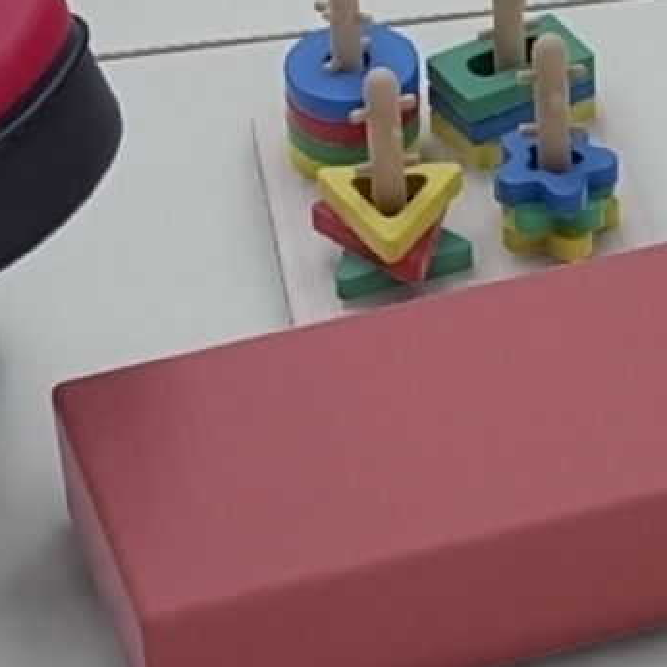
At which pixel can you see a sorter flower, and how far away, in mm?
(588, 218), 1197 mm

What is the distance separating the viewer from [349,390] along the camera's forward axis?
1095mm

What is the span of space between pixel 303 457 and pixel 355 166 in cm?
14.5

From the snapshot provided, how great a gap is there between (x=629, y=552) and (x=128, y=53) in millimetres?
363

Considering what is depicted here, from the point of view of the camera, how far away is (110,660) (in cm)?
108.7

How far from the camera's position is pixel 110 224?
4.128 feet

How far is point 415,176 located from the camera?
120.3cm

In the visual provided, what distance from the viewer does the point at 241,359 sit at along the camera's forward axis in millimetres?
1111

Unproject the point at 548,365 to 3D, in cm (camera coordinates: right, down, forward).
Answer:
(6.3, 0.9, 109.8)

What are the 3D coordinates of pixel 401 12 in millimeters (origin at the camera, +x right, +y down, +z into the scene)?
(25, -115, 1349)

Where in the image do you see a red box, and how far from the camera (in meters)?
[428,440], 1.075 meters

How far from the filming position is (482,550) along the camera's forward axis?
1.041 metres

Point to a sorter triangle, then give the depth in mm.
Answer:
(428, 201), 1190 mm

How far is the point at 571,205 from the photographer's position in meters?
1.191

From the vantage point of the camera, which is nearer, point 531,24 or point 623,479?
point 623,479

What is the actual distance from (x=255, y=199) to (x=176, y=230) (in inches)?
1.19

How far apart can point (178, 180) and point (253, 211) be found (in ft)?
0.108

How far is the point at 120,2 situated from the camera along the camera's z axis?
136.7cm
